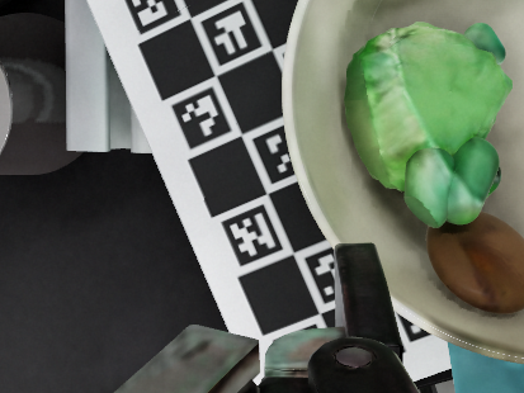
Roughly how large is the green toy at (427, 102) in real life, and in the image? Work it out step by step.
Actual size ≈ 5.4 cm
Opposite edges: (425, 224), (429, 24)
Apparent size = √((429 - 425)² + (224 - 24)²) = 200 px
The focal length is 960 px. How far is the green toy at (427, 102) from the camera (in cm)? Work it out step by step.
Distance from the camera = focal length · actual size / apparent size = 960 · 5.4 / 200 = 25.9 cm
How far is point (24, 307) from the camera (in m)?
0.385
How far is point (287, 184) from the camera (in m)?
0.296
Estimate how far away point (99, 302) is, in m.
0.376
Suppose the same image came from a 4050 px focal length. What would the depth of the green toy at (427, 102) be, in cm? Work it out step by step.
Distance from the camera = focal length · actual size / apparent size = 4050 · 5.4 / 200 = 109.3 cm
